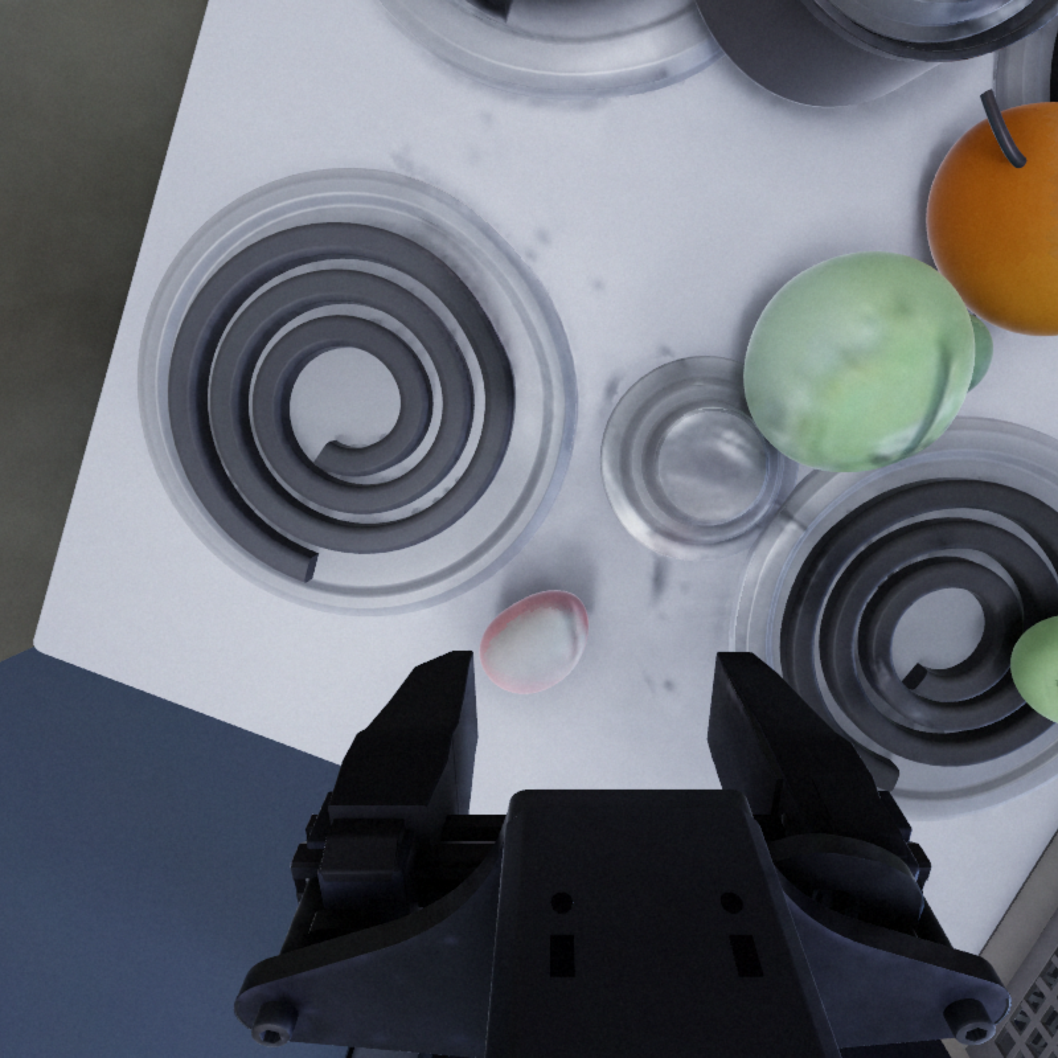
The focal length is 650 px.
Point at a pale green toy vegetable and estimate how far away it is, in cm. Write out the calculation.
Pixel: (844, 368)
Edge pixels: (783, 285), (936, 438)
Apparent size = √((936 - 783)² + (438 - 285)²) = 216 px
Actual size ≈ 5.1 cm
Distance from the camera = focal length · actual size / apparent size = 650 · 5.1 / 216 = 15.3 cm
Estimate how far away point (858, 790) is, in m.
0.10
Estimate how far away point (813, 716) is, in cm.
12.2
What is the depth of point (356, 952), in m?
0.08
